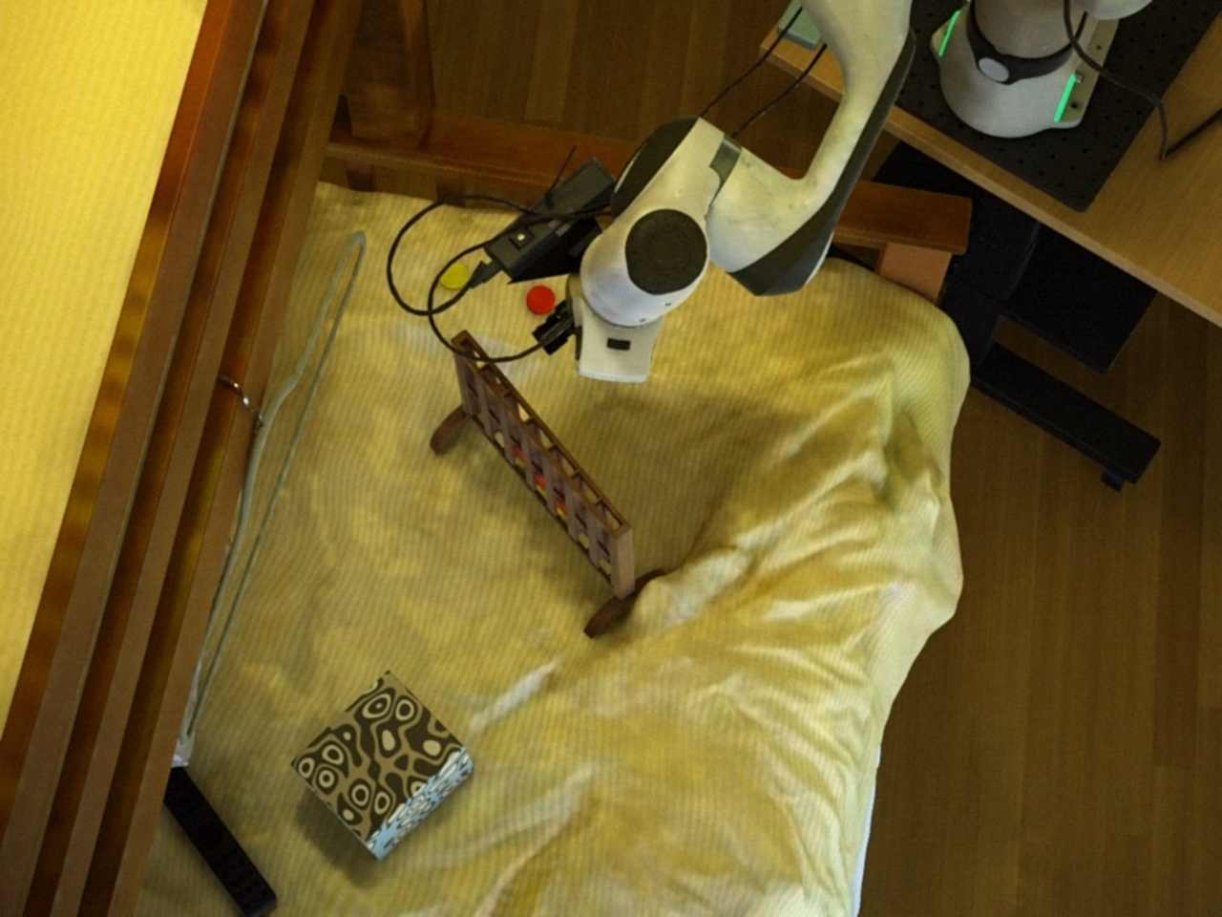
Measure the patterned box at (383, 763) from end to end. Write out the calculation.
Physical size ≈ 13.2 cm
Opposite edges: (333, 812), (434, 716)
Size in the image = √((434 − 333)² + (812 − 716)²) = 139 px
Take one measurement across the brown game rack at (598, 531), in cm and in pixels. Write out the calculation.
Physical size ≈ 27.3 cm
Opposite edges: (461, 404), (630, 606)
Size in the image = √((630 − 461)² + (606 − 404)²) = 263 px
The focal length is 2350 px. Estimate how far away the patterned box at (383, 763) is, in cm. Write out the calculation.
Depth = focal length × physical size / size in the image = 2350 × 13.2 / 139 = 223.2 cm
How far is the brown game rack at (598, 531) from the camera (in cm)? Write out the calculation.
Depth = focal length × physical size / size in the image = 2350 × 27.3 / 263 = 243.9 cm
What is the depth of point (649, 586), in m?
2.359
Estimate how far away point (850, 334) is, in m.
2.508
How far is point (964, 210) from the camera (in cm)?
245.7
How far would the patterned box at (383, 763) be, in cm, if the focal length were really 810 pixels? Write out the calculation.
Depth = focal length × physical size / size in the image = 810 × 13.2 / 139 = 76.9 cm
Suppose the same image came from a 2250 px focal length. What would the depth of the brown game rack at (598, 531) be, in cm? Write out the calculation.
Depth = focal length × physical size / size in the image = 2250 × 27.3 / 263 = 233.6 cm
